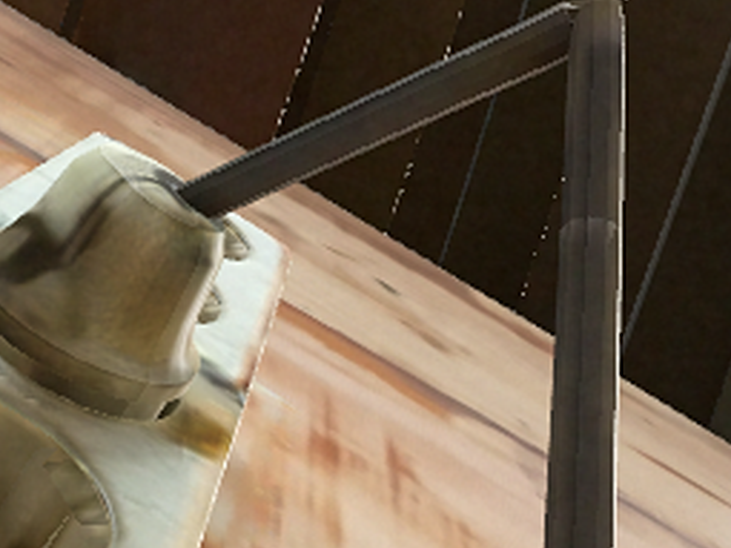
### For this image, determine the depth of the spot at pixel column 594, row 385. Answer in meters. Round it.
0.12

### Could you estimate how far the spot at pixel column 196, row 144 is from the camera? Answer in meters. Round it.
0.55

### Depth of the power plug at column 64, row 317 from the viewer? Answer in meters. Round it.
0.16

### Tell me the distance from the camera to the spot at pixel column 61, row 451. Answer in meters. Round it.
0.15

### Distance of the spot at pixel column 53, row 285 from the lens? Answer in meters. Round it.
0.16

